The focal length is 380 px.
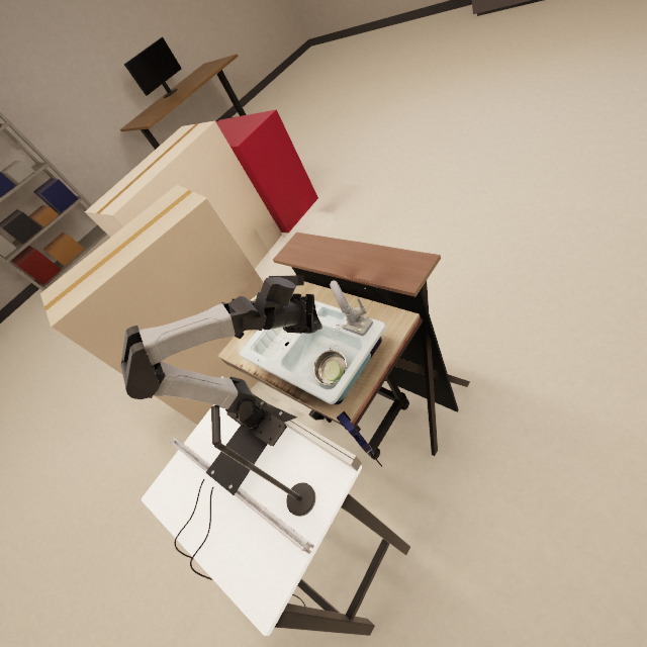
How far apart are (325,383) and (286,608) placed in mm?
520

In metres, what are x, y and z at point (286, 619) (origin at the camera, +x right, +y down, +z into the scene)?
(-0.083, 0.663, 0.859)

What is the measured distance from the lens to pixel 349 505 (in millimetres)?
968

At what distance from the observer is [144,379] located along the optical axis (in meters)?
0.78

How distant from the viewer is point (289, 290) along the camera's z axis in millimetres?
866

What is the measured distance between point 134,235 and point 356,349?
46.60 inches

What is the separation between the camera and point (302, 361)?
114.9 centimetres

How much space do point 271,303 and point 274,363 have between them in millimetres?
296

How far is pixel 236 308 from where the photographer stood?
0.84m

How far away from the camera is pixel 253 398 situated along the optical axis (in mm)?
980

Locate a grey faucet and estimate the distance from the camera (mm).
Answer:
(351, 313), 1047 mm

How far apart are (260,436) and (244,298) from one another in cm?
38.7

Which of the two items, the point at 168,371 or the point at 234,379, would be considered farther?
the point at 234,379

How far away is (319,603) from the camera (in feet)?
4.02

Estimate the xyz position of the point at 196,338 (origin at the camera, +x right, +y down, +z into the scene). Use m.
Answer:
(-0.269, 0.031, 0.813)

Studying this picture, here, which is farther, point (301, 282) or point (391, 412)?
point (391, 412)

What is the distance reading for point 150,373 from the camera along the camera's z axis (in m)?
0.78

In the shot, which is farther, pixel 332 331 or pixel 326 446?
pixel 332 331
